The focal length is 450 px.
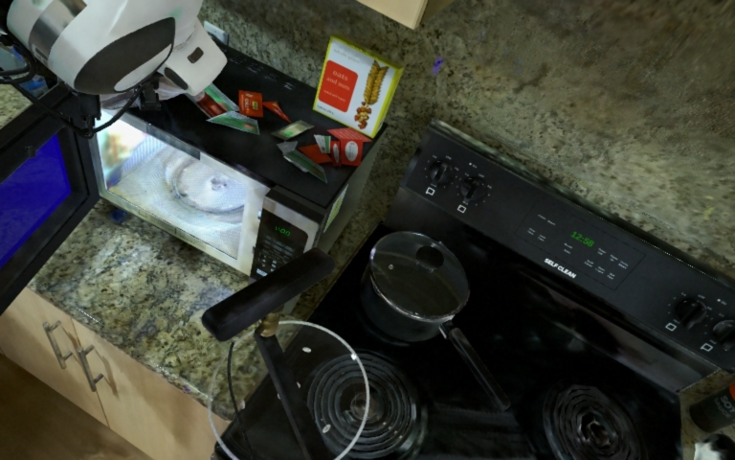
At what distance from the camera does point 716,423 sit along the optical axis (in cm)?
97.6

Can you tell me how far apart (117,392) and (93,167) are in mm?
555

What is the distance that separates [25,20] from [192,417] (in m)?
0.790

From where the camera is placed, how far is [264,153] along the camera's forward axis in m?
0.766

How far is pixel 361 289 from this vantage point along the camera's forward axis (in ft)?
2.904

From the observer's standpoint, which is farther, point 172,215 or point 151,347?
point 172,215

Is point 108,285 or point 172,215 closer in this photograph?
point 108,285

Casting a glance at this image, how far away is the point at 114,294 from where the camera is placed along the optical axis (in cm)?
83.2

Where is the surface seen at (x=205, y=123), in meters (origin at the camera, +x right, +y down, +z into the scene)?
(-0.277, -0.182, 0.773)

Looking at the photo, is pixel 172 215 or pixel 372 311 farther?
pixel 172 215

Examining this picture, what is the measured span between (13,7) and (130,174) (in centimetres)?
62.5

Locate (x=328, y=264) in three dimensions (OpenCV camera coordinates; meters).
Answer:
(-0.050, 0.045, 0.583)

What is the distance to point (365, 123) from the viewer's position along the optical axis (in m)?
0.871

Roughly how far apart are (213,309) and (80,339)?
2.131ft

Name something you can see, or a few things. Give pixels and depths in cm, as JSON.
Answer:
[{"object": "grey pot", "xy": [373, 301], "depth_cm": 83.6}, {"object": "sachet", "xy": [305, 165], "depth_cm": 76.3}, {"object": "sauce bottle", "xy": [708, 408], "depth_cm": 98.4}, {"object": "glass pot lid", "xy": [414, 274], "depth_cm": 83.5}]

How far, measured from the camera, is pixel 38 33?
14.78 inches

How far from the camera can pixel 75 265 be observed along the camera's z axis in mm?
847

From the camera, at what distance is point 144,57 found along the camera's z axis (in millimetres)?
413
